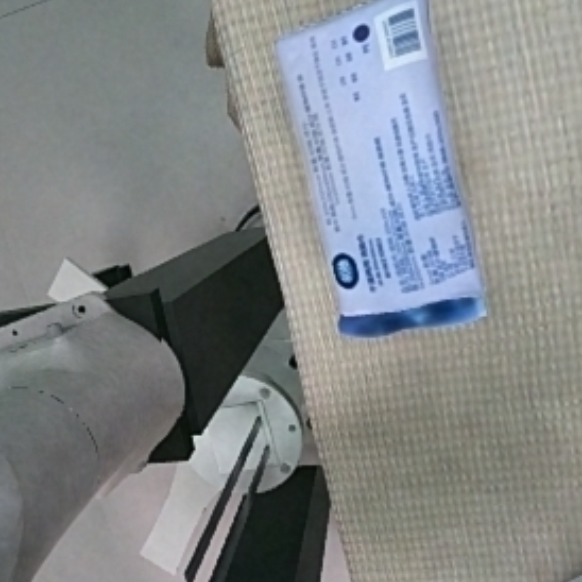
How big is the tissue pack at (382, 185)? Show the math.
Actual span ≈ 21.8 cm
Edge pixels: (348, 8), (410, 328)
Span in pixels = √((410 − 348)² + (328 − 8)²) = 326 px
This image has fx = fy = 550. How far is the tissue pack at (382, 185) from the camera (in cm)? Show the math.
Depth = focal length × actual span ÷ span in pixels = 550 × 21.8 ÷ 326 = 36.8 cm
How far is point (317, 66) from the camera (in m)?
0.371
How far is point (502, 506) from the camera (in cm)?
50.7
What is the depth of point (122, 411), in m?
0.438
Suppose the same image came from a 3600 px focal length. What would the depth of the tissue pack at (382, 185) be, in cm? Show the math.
Depth = focal length × actual span ÷ span in pixels = 3600 × 21.8 ÷ 326 = 240.7 cm
